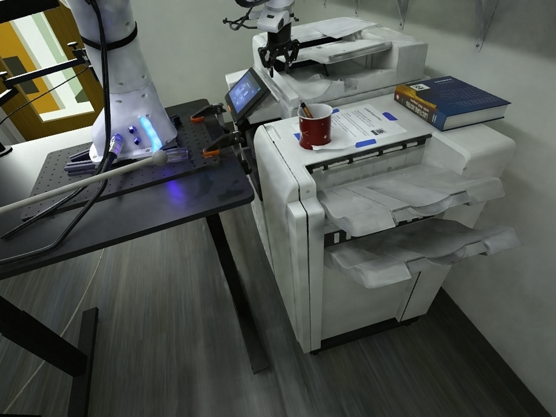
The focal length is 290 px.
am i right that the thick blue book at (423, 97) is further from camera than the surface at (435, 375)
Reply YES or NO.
NO

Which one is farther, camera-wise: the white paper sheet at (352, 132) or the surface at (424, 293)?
the surface at (424, 293)

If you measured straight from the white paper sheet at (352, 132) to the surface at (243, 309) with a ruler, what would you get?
974 millimetres

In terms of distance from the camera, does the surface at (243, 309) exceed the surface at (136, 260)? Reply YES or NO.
NO

